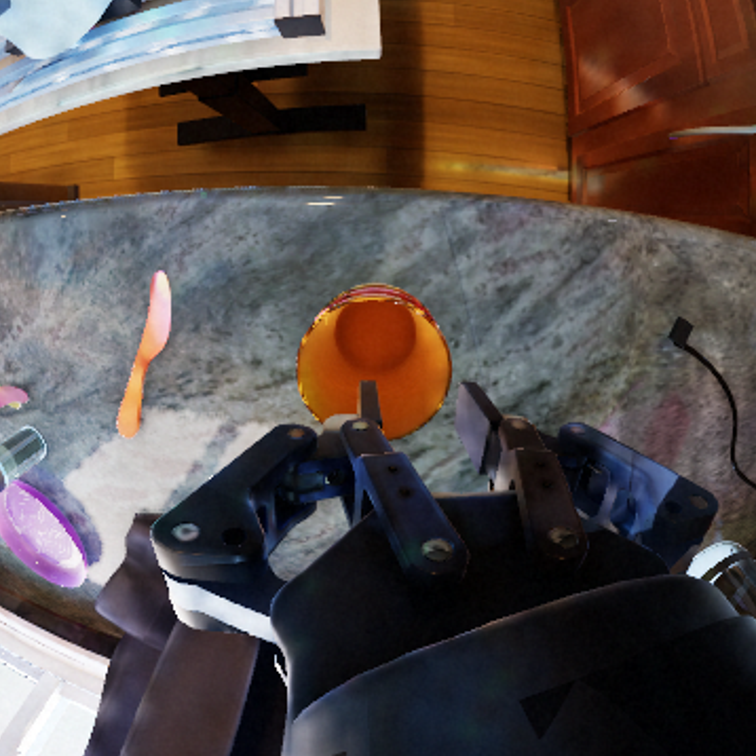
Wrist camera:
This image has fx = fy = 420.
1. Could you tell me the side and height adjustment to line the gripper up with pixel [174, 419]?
Correction is 186 millimetres to the left and 103 millimetres down.
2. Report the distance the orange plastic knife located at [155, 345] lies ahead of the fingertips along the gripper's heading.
Still 171 millimetres.
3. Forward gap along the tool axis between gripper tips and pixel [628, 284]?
It's 143 millimetres.
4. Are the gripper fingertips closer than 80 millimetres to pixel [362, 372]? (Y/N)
N
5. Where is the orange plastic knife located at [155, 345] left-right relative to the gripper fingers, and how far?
Close to 195 millimetres to the left.
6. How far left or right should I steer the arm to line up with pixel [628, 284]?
Around 210 millimetres to the right.
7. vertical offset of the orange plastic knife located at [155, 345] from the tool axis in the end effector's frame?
The up/down offset of the orange plastic knife located at [155, 345] from the tool axis, in the gripper's own frame, is 31 millimetres down.
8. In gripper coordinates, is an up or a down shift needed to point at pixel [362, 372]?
For pointing at pixel [362, 372], the required vertical shift in the gripper's own frame is down.
